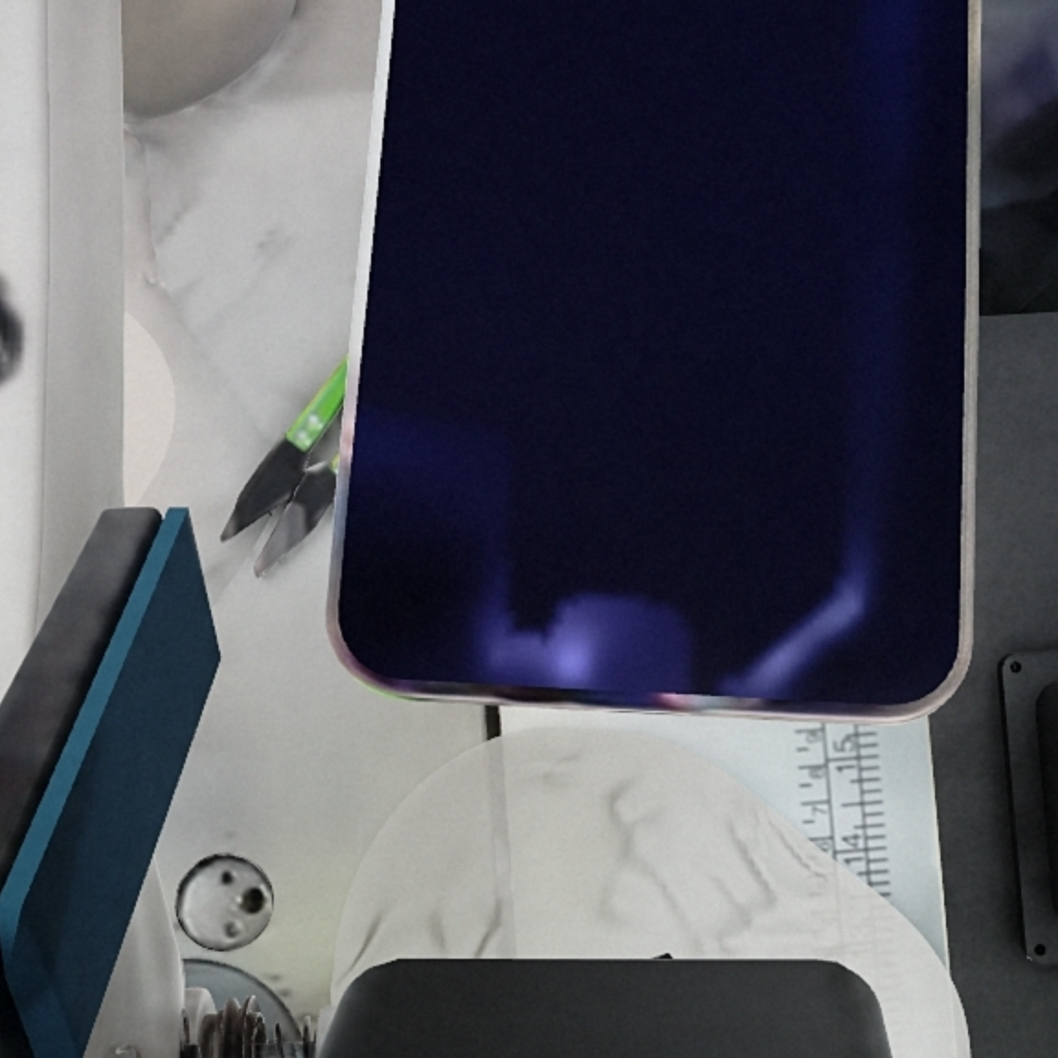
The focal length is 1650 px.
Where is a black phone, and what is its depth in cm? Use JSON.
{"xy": [684, 406], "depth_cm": 19.9}
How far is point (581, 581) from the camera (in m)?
0.195
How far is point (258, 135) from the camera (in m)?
0.462
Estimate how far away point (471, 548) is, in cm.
19.6
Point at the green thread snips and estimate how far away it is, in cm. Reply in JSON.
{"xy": [291, 528], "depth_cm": 45.3}
